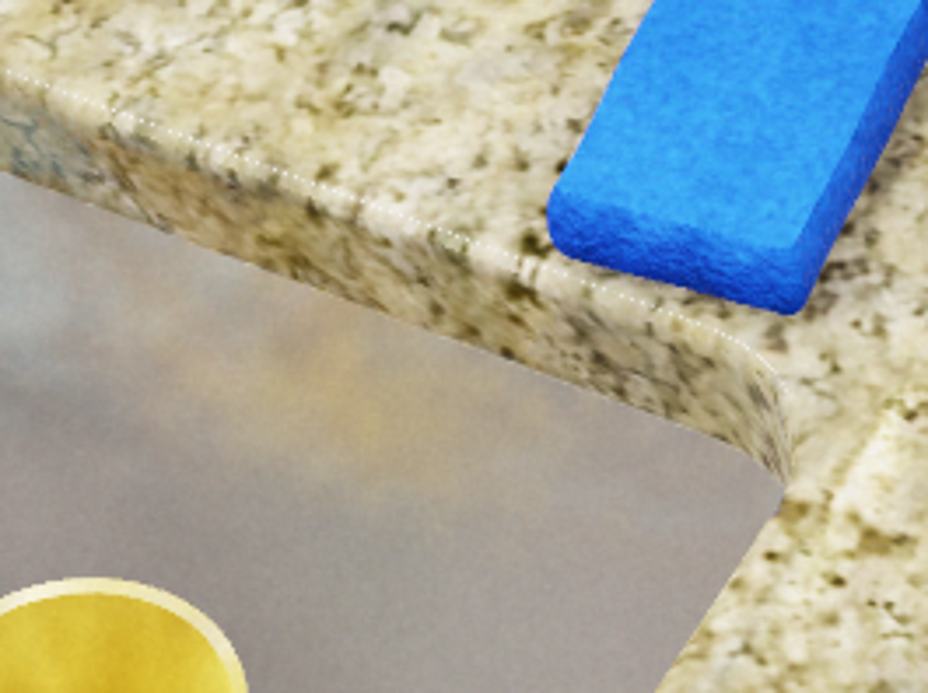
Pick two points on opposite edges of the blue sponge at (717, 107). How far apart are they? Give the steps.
Physical span ~ 6.4 cm
Opposite edges: (619, 57), (864, 182)
Span in pixels = sqrt((864 - 619)**2 + (182 - 57)**2) = 275 px
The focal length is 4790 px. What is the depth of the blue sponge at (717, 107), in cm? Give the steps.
Depth = focal length * physical span / span in pixels = 4790 * 6.4 / 275 = 111.5 cm
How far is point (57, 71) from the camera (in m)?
1.124
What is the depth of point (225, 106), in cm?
111.5
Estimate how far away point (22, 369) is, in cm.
122.1
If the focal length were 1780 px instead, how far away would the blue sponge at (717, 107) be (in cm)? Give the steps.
Depth = focal length * physical span / span in pixels = 1780 * 6.4 / 275 = 41.4 cm
